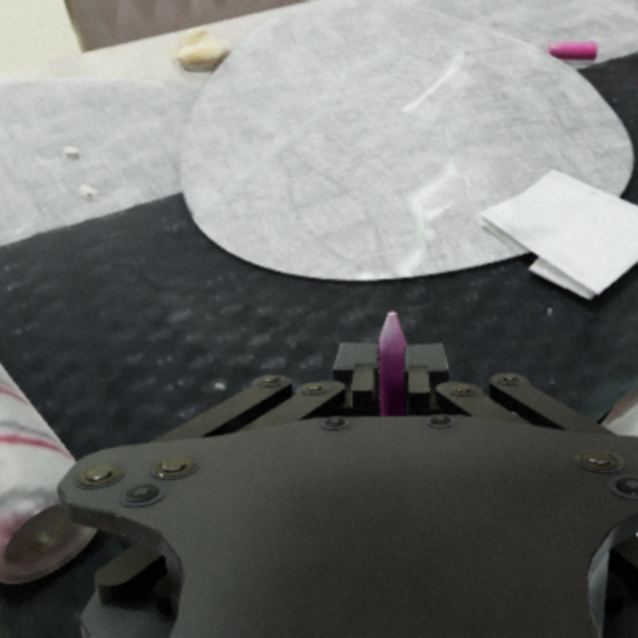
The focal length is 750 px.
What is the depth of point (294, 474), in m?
0.104
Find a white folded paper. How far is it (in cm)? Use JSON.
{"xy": [562, 208], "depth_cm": 49.7}
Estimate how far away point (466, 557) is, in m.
0.085
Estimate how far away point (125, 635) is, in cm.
10.5
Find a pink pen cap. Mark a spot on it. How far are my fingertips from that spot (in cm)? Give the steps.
Where the fingertips would meet: pixel (392, 366), depth ≈ 17.6 cm
Pink pen cap: pixel (562, 47), depth ≈ 64.7 cm
Ahead = object depth − fingertip depth = 64.7 − 17.6 = 47.1 cm
Right of the fingertips ≈ 14.3 cm
Down from the fingertips ≈ -24.4 cm
Total distance = √(ahead² + right² + down²) = √(47.1² + 14.3² + (-24.4)²) = 54.9 cm
